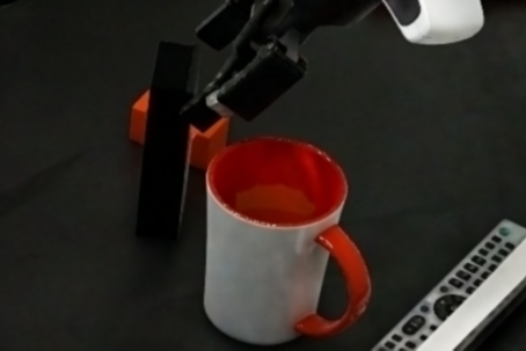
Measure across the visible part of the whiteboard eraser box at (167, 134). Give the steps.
Real size ≈ 13.7 cm
Endpoints: (156, 238), (178, 43)
Apparent size = √((178 - 156)² + (238 - 43)²) = 196 px
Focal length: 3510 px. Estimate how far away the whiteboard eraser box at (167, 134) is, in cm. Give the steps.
Distance = focal length · real size / apparent size = 3510 · 13.7 / 196 = 245.3 cm
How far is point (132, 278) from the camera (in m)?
2.319
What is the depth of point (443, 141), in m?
2.477
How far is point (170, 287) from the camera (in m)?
2.317
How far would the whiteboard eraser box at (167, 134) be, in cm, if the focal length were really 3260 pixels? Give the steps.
Distance = focal length · real size / apparent size = 3260 · 13.7 / 196 = 227.9 cm
